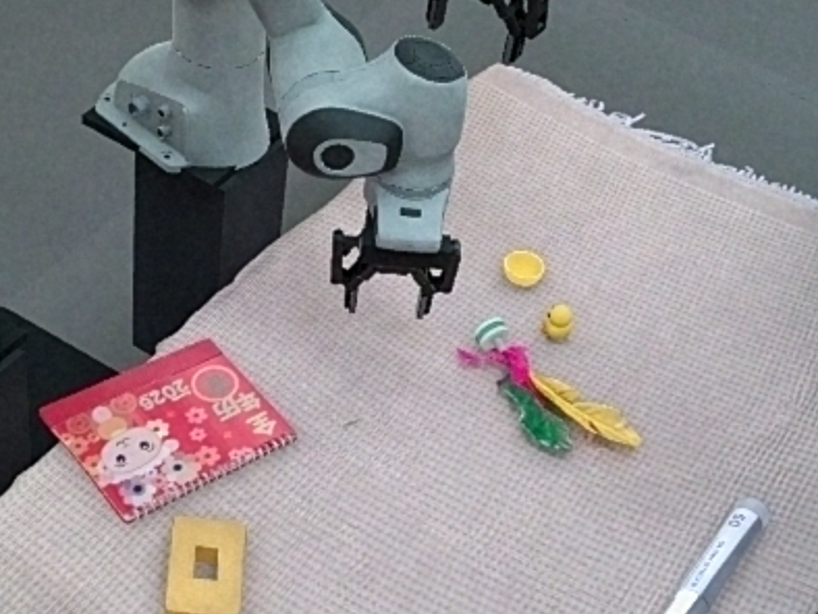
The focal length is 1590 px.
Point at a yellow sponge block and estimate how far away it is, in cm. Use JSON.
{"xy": [219, 594], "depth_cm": 150.8}
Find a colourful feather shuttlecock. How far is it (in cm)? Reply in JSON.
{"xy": [526, 386], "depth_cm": 176.8}
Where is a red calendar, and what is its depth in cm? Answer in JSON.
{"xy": [194, 442], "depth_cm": 165.5}
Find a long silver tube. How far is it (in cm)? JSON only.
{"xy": [715, 567], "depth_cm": 159.9}
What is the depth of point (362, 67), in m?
1.49
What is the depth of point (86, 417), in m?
1.66
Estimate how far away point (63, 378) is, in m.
2.46
